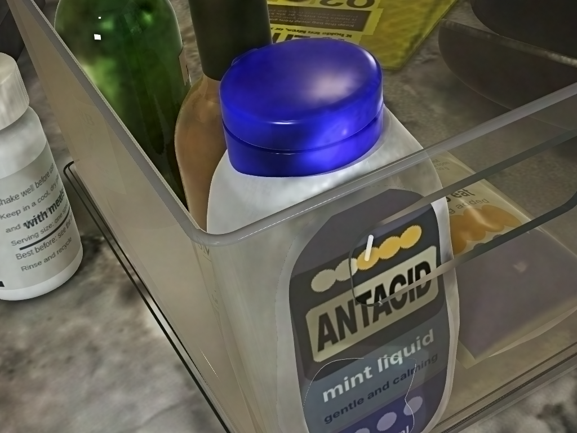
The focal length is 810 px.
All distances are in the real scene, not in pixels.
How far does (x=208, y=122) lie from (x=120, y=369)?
0.126 m

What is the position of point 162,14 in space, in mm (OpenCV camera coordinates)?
(-50, -80, 321)

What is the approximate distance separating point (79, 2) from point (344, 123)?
170 millimetres

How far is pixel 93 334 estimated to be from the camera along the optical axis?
0.333 metres

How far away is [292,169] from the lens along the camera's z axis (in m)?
0.188

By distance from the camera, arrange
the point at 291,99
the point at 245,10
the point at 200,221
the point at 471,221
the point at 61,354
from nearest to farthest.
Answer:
the point at 291,99 → the point at 245,10 → the point at 200,221 → the point at 471,221 → the point at 61,354

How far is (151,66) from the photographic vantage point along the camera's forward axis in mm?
322

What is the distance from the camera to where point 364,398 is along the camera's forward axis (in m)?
0.233

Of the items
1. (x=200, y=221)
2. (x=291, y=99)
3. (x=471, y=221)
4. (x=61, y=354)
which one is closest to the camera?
(x=291, y=99)

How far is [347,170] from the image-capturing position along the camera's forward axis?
18.9 cm

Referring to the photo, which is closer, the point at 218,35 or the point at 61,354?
the point at 218,35

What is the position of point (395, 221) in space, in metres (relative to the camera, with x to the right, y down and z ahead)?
(0.027, 0.001, 0.203)

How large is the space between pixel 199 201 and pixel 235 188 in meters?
0.053

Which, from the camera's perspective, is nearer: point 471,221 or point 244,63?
point 244,63

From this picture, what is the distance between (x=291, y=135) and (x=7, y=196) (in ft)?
0.582

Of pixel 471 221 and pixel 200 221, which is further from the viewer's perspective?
pixel 471 221

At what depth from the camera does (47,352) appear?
328 mm

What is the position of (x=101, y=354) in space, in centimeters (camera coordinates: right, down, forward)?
(-7.5, 5.5, 32.3)

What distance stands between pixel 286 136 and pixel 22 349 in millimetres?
198

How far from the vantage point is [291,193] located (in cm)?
18.9

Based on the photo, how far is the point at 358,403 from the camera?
23.3cm

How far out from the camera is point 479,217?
0.992ft

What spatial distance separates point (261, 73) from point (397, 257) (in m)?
0.059
